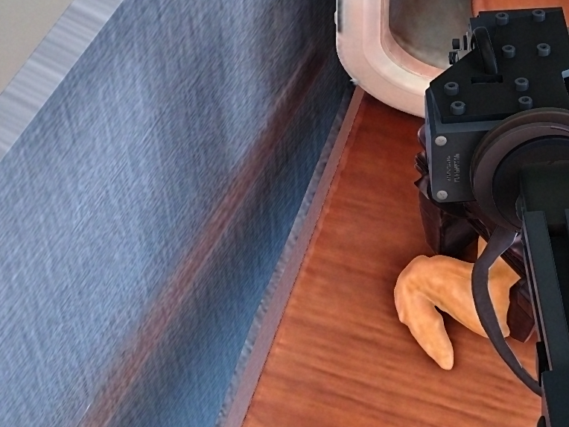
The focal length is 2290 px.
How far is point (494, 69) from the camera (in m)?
0.79
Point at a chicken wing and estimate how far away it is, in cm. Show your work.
Location: (418, 311)
Endpoints: (429, 257), (450, 368)
Apparent span = √((450 - 429)² + (368 - 257)²) = 113 px
Real span ≈ 4.8 cm
Depth = focal length × real span / apparent span = 2290 × 4.8 / 113 = 97.3 cm
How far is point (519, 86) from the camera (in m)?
0.78
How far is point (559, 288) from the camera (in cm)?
70.8
